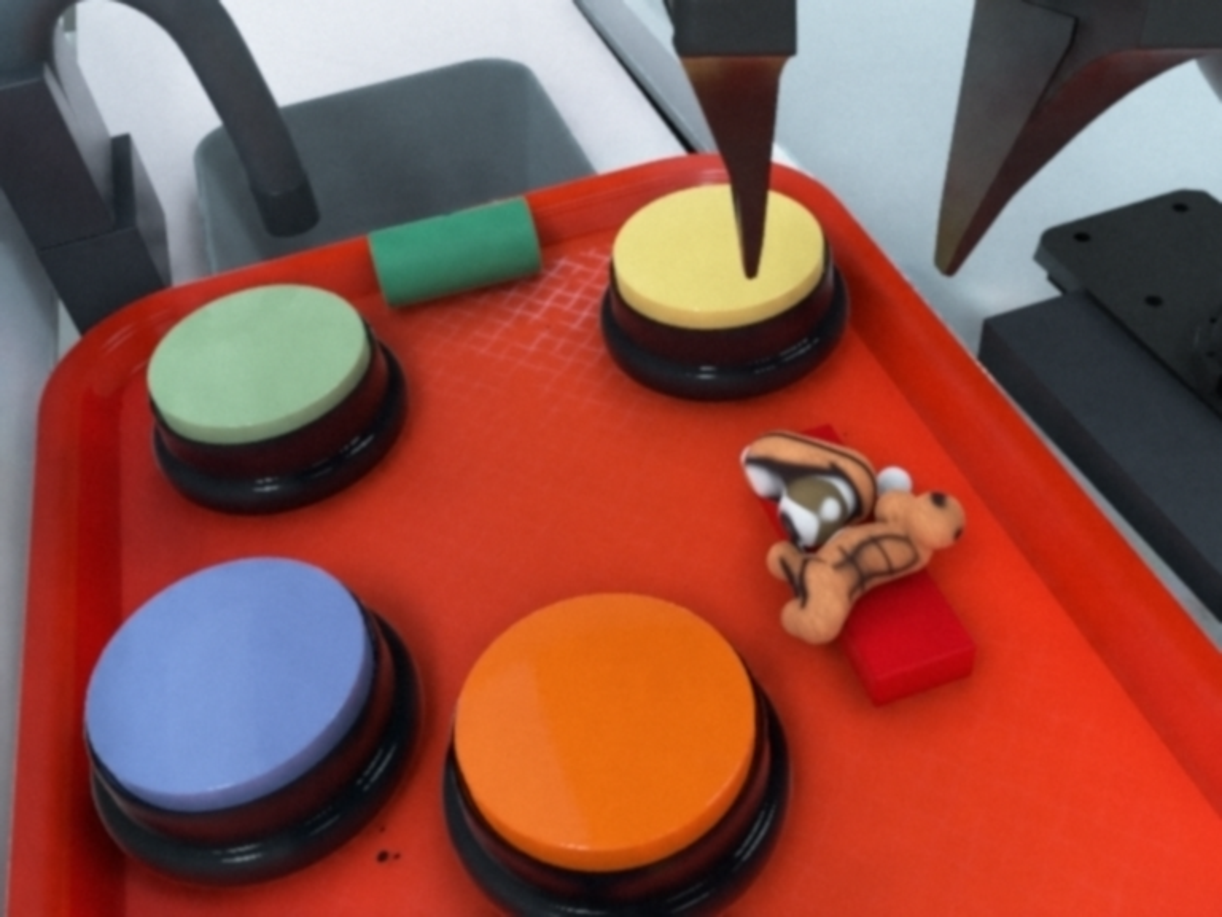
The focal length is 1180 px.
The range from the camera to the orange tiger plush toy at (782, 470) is 12.8in.
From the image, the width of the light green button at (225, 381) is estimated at 3.2in.
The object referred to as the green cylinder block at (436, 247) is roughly 2.3in long.
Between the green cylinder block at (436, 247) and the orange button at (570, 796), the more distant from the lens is the green cylinder block.
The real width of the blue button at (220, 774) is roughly 3.2in.
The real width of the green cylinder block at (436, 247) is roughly 1.1in.
